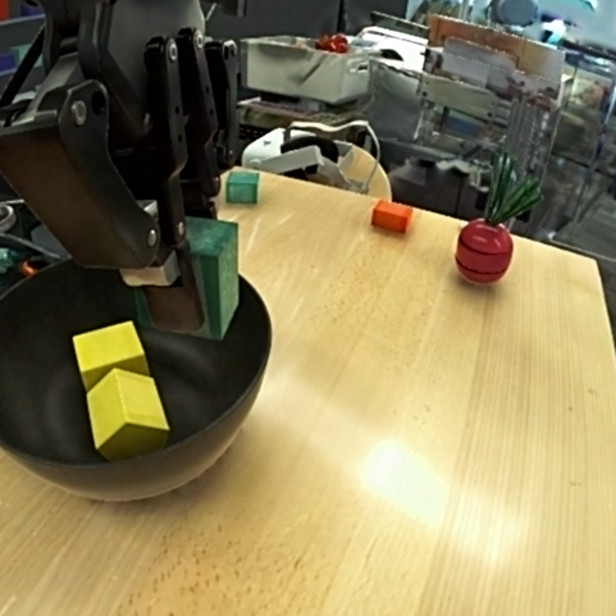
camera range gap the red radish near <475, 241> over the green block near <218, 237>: 0.208 m
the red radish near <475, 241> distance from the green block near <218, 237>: 0.272 m
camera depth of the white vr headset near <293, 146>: 0.782 m
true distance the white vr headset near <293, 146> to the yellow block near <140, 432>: 0.643 m
